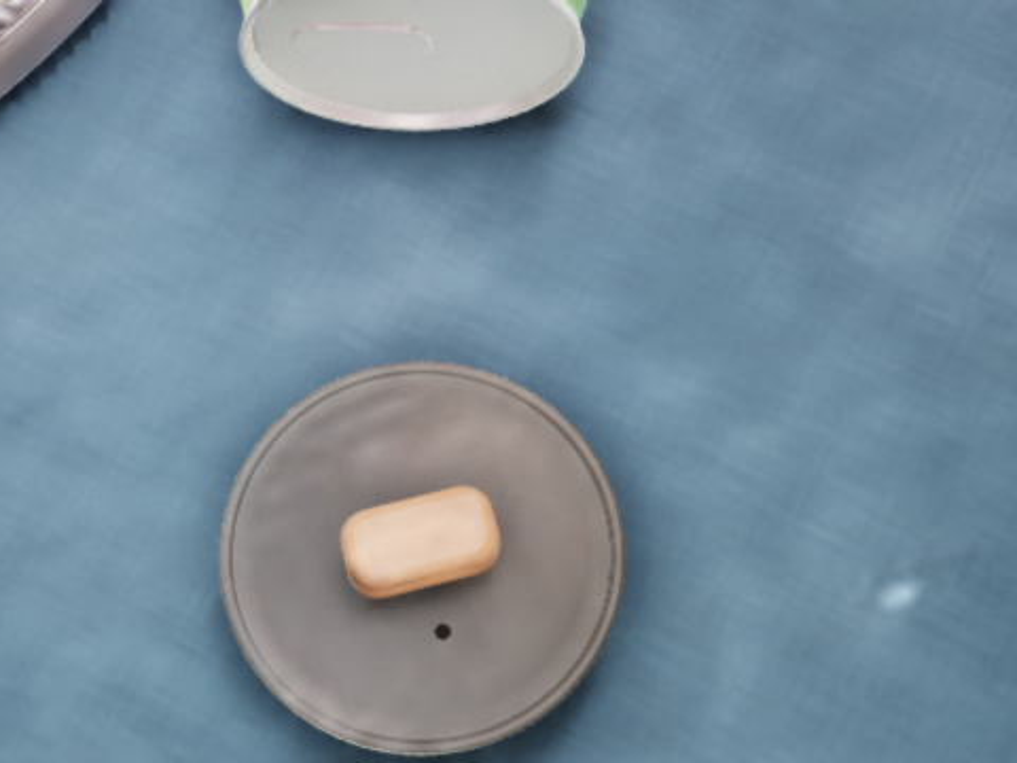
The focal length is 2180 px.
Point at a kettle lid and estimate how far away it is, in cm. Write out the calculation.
Pixel: (443, 626)
Endpoints: (218, 557), (625, 557)
Size in pixels = 625 - 218 = 407 px
Physical size ≈ 5.8 cm
Distance from the camera = focal length × physical size / size in pixels = 2180 × 5.8 / 407 = 31.1 cm
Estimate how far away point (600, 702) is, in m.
0.32
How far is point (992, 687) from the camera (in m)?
0.32
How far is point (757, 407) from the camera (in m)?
0.33
